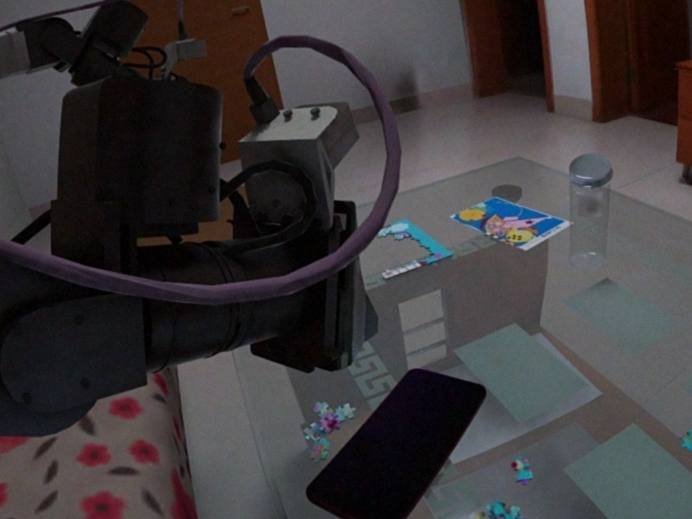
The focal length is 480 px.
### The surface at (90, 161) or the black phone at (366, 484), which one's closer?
surface at (90, 161)

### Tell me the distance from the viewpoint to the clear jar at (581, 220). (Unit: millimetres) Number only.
521

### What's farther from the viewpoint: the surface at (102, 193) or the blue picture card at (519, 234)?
blue picture card at (519, 234)

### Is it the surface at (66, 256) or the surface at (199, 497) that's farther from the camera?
surface at (199, 497)

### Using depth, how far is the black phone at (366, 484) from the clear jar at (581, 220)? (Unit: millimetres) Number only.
382

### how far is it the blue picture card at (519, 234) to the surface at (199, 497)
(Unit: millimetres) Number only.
758

